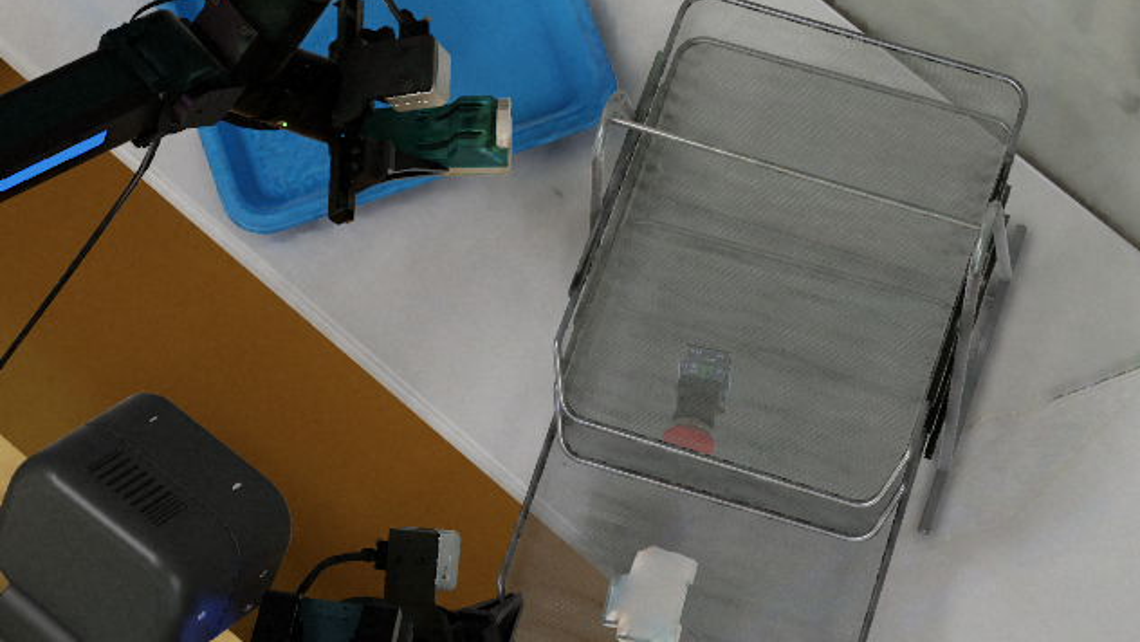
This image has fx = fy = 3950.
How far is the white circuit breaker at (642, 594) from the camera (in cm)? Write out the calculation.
Actual size ≈ 5.4 cm
Edge pixels: (609, 586), (683, 604)
Apparent size = √((683 − 609)² + (604 − 586)²) = 76 px
Depth = focal length × actual size / apparent size = 3950 × 5.4 / 76 = 280.7 cm
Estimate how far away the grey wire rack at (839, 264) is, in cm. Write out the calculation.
Actual size ≈ 30.1 cm
Edge pixels: (568, 306), (973, 395)
Apparent size = √((973 − 568)² + (395 − 306)²) = 415 px
Depth = focal length × actual size / apparent size = 3950 × 30.1 / 415 = 286.5 cm
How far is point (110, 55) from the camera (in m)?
2.60
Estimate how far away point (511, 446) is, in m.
2.94
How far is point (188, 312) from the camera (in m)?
3.76
